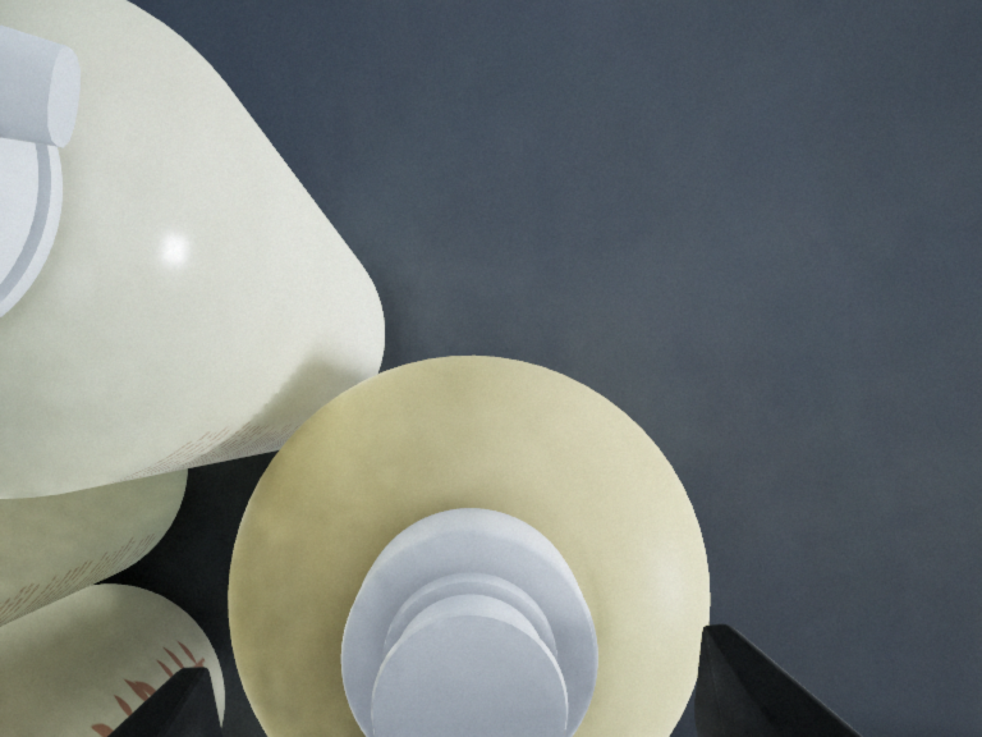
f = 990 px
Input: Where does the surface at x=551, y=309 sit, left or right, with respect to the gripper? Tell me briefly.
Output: Right, as far as I can tell.
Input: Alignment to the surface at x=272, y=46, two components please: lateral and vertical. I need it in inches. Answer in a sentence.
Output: You'd go 1.9 inches left and 1.5 inches up.
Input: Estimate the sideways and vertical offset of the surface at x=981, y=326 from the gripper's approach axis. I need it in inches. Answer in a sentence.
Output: The in-plane displacement from the gripper axis to the surface at x=981, y=326 amounts to 5.5 inches right and 1.1 inches down.
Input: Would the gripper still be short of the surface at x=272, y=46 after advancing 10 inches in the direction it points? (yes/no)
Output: No
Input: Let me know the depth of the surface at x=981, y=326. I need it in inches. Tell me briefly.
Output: Approximately 10.4 inches.
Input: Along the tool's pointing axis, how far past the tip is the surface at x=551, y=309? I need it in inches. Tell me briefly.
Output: About 6.1 inches along the axis.
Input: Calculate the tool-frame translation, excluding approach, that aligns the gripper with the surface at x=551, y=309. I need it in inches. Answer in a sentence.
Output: The gripper should go 1.0 inches right and 0.9 inches down.
